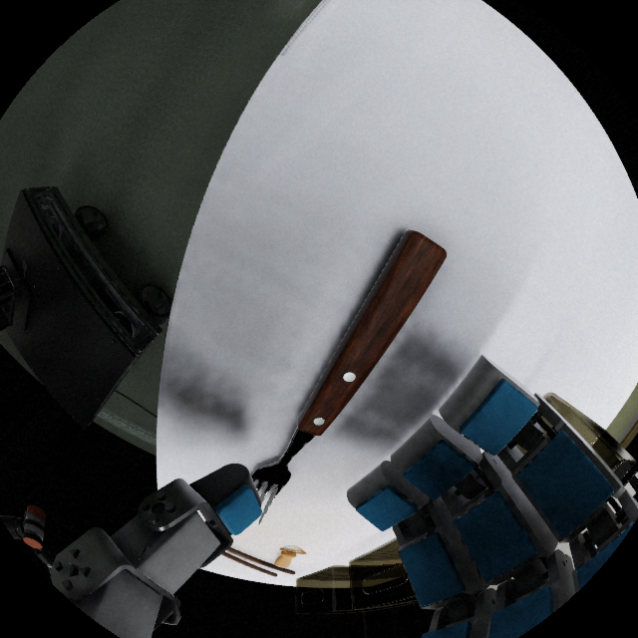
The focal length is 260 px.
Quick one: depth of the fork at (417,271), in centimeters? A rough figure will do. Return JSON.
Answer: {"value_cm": 8}
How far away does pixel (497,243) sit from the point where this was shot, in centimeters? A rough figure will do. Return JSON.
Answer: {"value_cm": 9}
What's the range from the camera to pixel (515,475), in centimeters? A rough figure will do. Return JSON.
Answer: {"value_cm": 6}
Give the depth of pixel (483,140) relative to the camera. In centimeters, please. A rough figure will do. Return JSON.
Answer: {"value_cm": 7}
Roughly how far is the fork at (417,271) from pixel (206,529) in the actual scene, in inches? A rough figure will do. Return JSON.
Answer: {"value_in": 5}
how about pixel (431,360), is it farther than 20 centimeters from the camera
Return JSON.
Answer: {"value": false}
